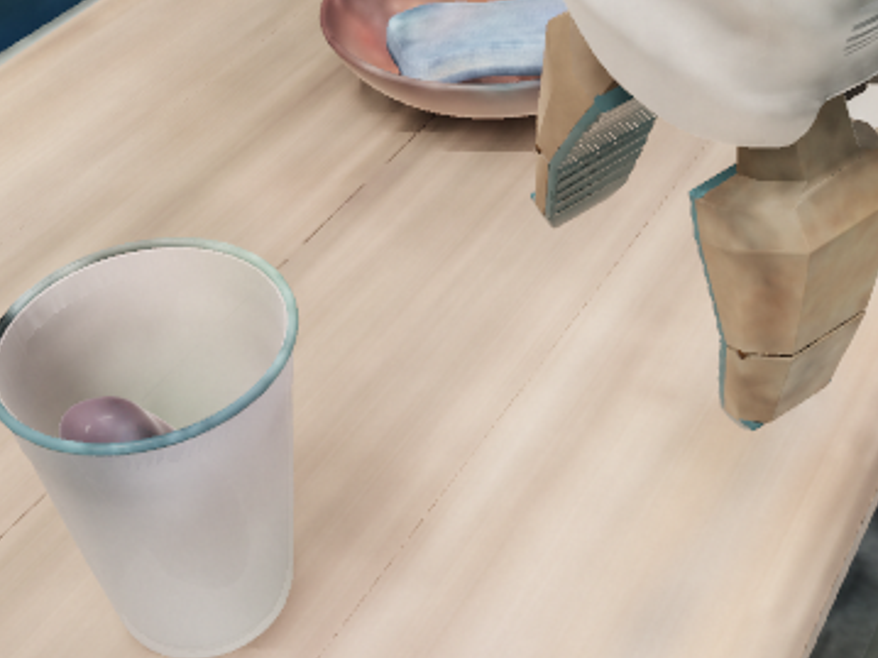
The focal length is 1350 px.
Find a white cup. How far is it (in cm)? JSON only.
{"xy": [184, 360], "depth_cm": 50.4}
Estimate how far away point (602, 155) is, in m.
0.42
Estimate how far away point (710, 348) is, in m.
0.59
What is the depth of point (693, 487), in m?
0.52
